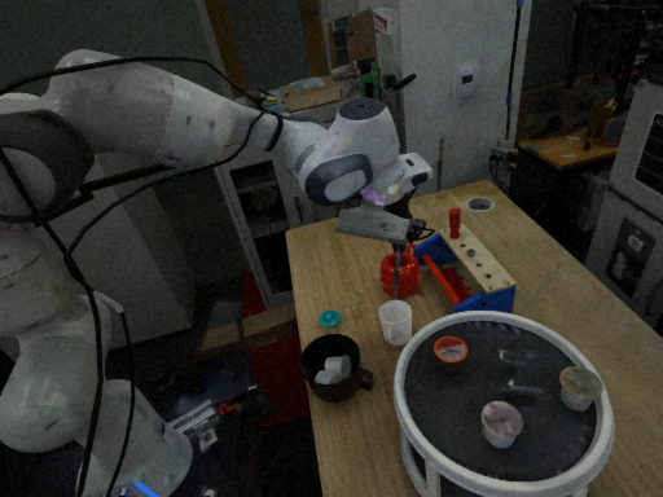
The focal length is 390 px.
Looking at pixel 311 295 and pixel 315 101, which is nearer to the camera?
pixel 311 295

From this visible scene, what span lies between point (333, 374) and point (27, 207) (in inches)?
24.37

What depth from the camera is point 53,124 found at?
1.257 ft

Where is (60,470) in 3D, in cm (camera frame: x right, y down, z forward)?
(-61.2, 50.1, 88.4)

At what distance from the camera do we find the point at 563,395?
0.555 m

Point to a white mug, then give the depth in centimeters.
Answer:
(400, 311), 92.7 centimeters

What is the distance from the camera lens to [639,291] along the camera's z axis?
105.1cm

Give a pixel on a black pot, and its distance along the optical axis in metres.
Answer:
(317, 360), 0.885 metres

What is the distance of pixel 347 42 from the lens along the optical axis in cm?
177.1

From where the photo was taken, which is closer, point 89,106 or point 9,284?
point 89,106

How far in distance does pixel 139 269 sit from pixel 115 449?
1.398 metres

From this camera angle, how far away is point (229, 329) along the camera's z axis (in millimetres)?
2181

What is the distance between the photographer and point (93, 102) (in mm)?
409

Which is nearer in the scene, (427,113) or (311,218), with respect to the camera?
(427,113)

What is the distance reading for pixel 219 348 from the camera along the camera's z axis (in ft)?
6.828

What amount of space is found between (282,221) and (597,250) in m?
1.300

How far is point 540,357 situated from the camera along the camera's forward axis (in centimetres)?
62.7

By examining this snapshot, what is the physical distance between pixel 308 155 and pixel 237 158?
1.128 m

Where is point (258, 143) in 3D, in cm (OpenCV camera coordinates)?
(-11.9, -17.2, 63.9)
